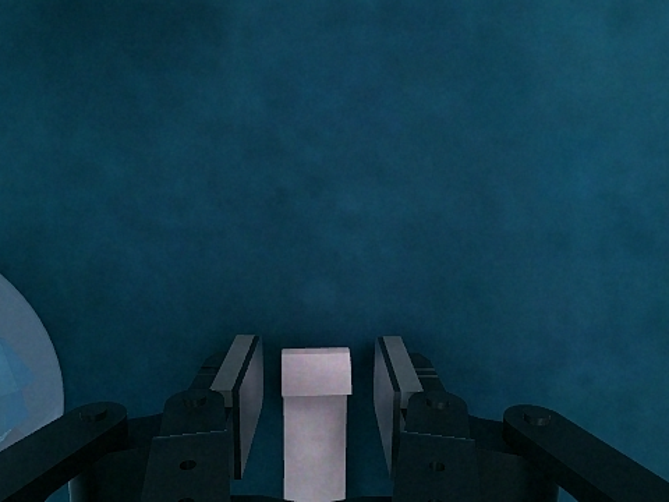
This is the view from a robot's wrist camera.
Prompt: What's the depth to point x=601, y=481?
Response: approximately 87 millimetres

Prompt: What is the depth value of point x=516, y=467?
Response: approximately 103 millimetres

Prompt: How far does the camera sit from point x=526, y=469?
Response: approximately 103 millimetres

